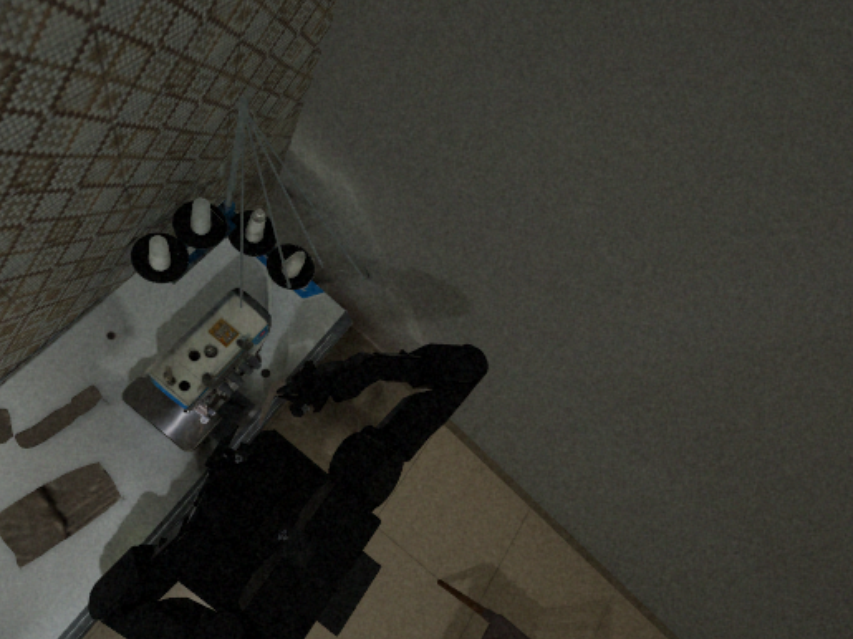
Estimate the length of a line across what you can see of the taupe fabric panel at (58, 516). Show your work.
True size ≈ 13.8 cm
Edges: (39, 487), (71, 536)
Size in the image = √((71 − 39)² + (536 − 487)²) = 59 px
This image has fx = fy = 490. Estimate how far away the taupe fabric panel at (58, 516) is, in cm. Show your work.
Distance = focal length × true size ÷ size in the image = 490 × 13.8 ÷ 59 = 114.6 cm
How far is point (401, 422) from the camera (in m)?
1.019
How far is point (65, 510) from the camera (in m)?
1.154
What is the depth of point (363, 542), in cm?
89.5
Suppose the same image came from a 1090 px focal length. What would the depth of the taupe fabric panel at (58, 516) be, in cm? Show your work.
Distance = focal length × true size ÷ size in the image = 1090 × 13.8 ÷ 59 = 254.9 cm
